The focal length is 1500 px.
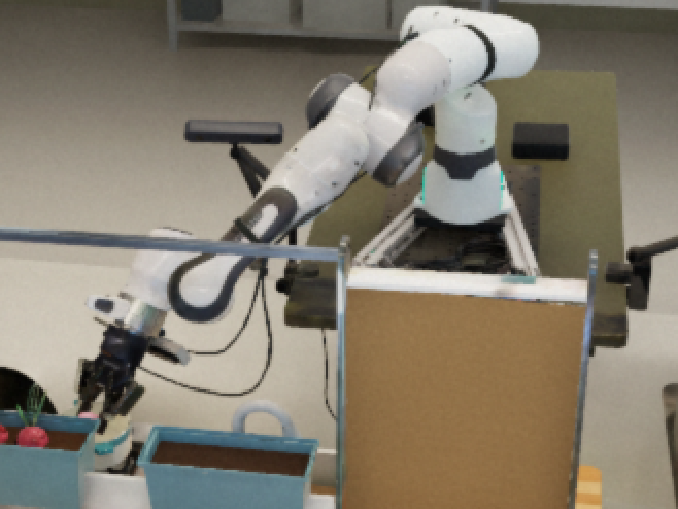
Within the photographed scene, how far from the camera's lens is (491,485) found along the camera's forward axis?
222.4 cm

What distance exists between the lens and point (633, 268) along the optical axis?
2730mm

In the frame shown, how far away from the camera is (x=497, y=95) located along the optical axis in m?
3.54

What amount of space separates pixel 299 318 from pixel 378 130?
0.39m

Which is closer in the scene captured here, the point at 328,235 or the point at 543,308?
the point at 543,308

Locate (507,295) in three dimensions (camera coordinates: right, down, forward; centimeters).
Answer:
(22.8, 5.6, 205.3)

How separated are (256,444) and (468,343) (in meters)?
0.38

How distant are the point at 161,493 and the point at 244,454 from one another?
138mm

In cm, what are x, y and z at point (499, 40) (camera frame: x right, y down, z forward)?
(27.8, -37.2, 265.0)

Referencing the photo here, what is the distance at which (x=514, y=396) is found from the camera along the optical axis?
2139mm

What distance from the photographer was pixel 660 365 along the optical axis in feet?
12.57

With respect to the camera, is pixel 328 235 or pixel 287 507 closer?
pixel 287 507

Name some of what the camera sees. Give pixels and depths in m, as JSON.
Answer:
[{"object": "teal planter box", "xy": [211, 491], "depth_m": 2.219}]

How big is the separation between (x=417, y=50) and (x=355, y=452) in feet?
2.33

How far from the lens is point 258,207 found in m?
2.35

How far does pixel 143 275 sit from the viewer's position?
239.6 cm

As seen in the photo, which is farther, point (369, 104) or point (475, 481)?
point (369, 104)

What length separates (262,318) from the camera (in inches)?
159.03
